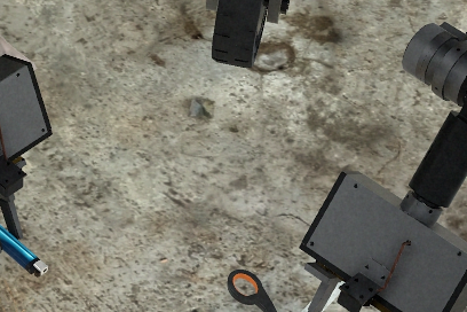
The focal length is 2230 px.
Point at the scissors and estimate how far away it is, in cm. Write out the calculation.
Position in the image: (263, 299)
Edge pixels: (236, 301), (263, 286)
Span in pixels = √((263 - 236)² + (301 - 286)²) = 31 px
True span ≈ 3.1 cm
Depth = focal length · true span / span in pixels = 2230 · 3.1 / 31 = 223.0 cm
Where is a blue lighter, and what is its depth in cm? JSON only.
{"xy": [39, 267], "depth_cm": 219.2}
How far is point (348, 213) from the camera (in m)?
2.02
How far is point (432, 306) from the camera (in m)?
1.99
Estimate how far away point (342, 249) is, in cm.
202.7
